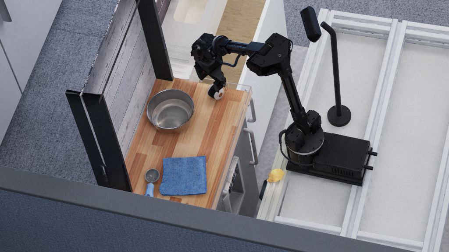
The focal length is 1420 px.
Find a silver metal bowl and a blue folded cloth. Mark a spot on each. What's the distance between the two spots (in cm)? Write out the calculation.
Silver metal bowl: at (180, 110), depth ~ 357.7 cm
Blue folded cloth: at (192, 179), depth ~ 345.8 cm
Difference in the image plane ~ 17.4 cm
Depth difference = 357.7 - 345.8 = 11.9 cm
Straight-line distance = sqrt(difference in the image plane**2 + depth difference**2) = sqrt(17.4**2 + 11.9**2) = 21.1 cm
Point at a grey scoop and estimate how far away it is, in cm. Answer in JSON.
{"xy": [151, 175], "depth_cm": 347.9}
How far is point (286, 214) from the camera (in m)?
3.438
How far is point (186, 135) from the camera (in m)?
3.536
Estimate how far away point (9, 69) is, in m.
4.158
